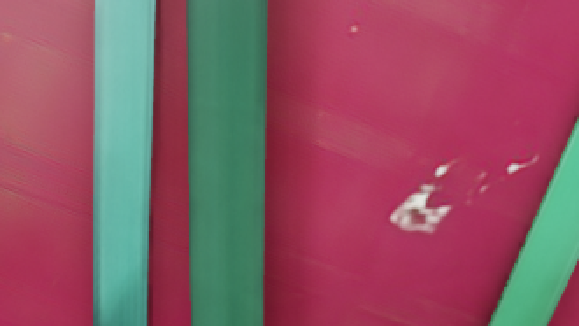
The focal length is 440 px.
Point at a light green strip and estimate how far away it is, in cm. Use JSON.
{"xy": [560, 244], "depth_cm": 12.6}
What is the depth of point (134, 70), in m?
0.12
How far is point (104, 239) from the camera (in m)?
0.13
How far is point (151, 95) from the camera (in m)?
0.12
